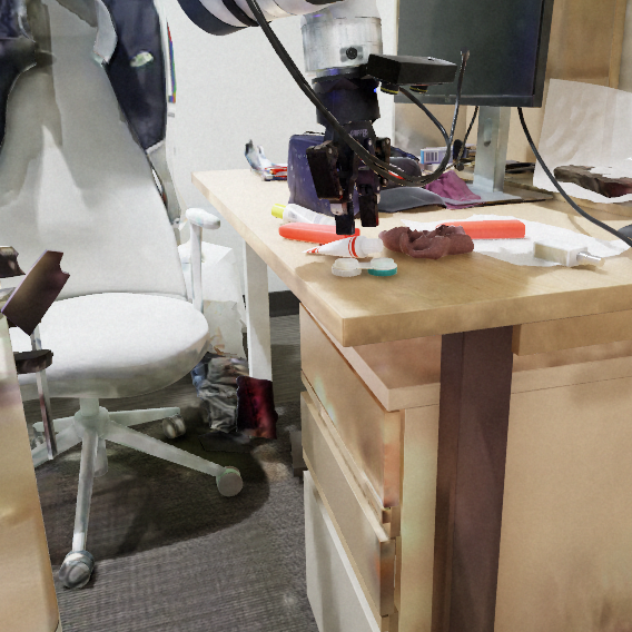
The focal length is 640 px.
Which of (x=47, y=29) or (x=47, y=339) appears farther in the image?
(x=47, y=29)

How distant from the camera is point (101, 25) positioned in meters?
1.424

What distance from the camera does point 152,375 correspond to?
1.326m

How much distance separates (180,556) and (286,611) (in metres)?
0.285

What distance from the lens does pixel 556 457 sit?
0.745 metres

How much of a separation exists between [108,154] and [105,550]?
0.919 m

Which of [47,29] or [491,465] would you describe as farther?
[47,29]

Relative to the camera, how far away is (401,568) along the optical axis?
0.738 metres

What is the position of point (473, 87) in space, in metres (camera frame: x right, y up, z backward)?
(0.262, 0.380, -1.044)

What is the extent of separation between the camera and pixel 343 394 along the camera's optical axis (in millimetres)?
825

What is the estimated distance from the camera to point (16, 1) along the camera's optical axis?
139.6cm

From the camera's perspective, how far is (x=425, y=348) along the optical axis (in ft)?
2.493

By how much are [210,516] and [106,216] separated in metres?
0.775

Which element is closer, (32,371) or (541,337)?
(541,337)

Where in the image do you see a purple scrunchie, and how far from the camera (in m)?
(415, 243), 0.746 m

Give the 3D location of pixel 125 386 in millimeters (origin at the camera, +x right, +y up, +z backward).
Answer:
(-387, -142, -1317)

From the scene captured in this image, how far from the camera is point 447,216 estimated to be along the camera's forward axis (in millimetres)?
995

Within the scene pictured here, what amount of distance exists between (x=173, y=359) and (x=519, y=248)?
31.62 inches
